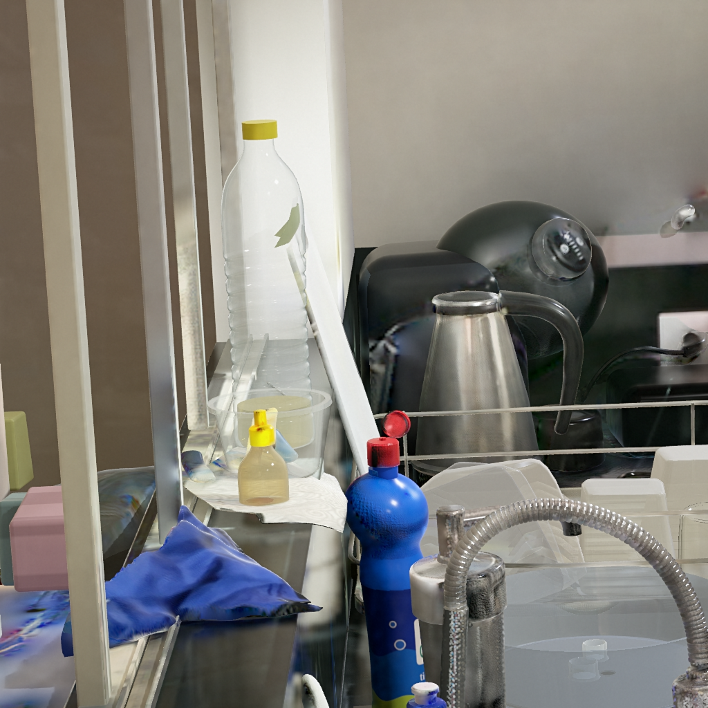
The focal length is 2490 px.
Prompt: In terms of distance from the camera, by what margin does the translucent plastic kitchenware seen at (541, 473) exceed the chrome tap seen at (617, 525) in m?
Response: 0.55 metres

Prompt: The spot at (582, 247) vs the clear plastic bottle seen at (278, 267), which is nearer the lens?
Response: the clear plastic bottle seen at (278, 267)

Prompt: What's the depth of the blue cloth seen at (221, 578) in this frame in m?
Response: 1.70 metres

